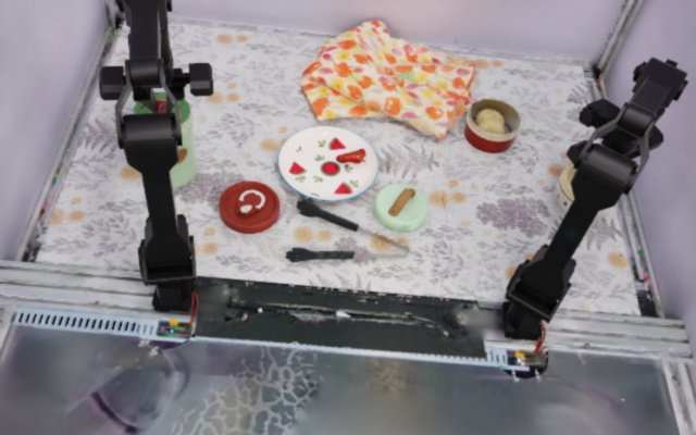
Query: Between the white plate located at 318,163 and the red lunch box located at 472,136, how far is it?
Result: 34 centimetres.
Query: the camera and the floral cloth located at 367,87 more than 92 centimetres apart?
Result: Yes.
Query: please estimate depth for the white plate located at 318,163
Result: 150 centimetres.
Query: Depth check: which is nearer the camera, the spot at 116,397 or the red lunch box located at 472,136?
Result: The spot at 116,397.
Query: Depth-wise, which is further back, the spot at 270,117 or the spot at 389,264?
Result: The spot at 270,117.
